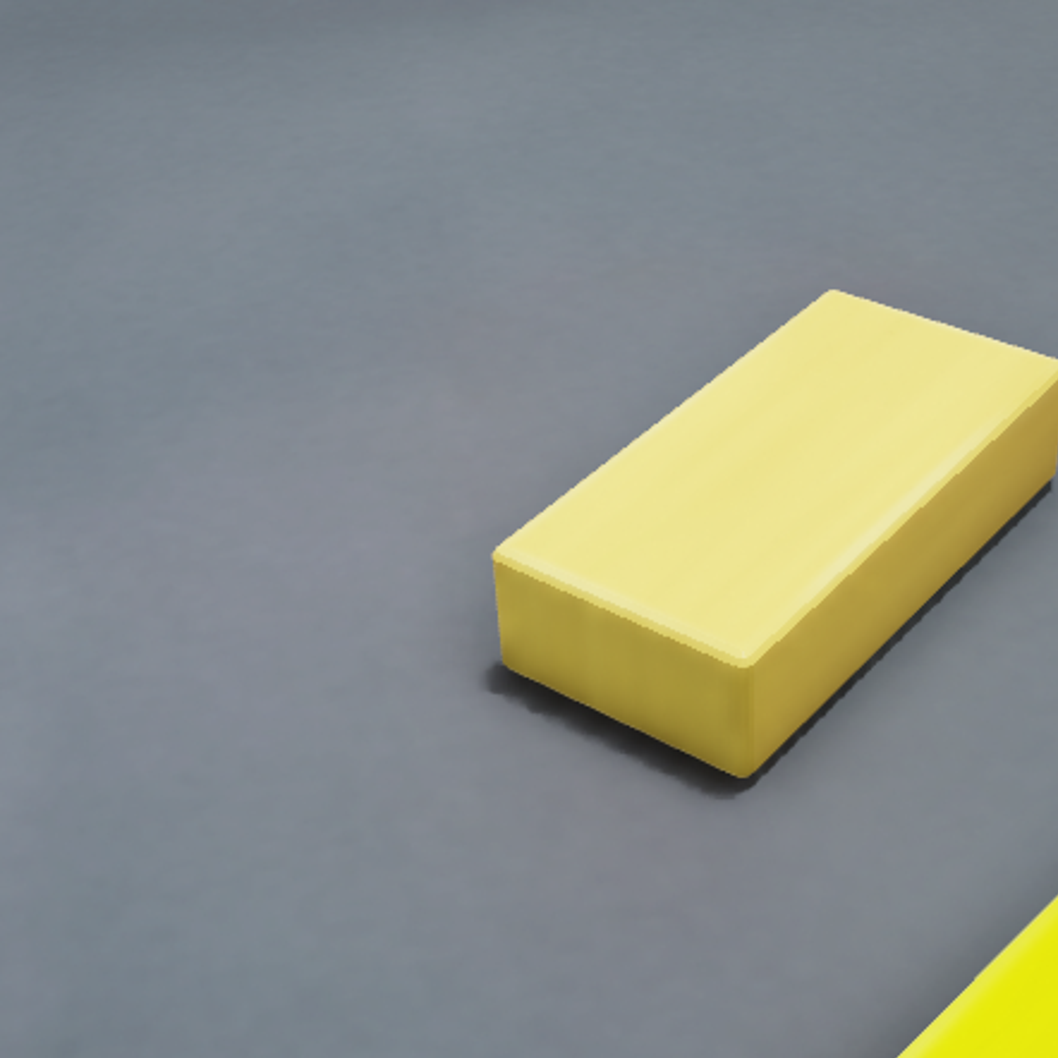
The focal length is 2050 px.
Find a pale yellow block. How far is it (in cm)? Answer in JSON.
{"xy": [805, 575], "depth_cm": 19.1}
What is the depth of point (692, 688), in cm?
18.8
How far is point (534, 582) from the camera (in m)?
0.196
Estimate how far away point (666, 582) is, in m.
0.192
